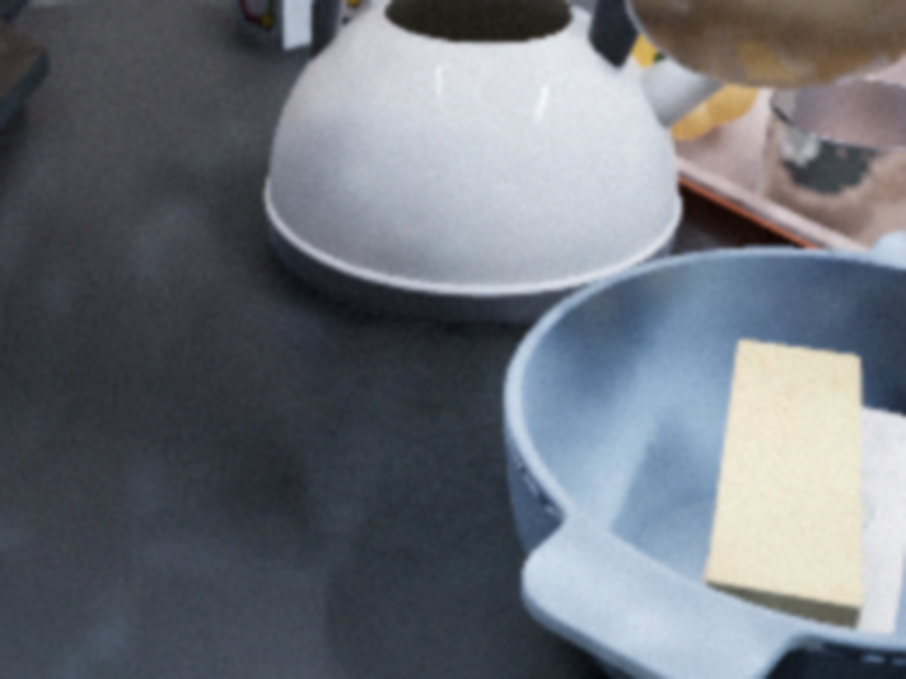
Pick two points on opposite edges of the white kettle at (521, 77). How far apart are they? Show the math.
True size ≈ 10.9 cm
Endpoints: (311, 26), (685, 118)
Size in the image = √((685 - 311)² + (118 - 26)²) = 385 px
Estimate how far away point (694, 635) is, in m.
0.20
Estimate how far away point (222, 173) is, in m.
0.45
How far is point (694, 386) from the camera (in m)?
0.31
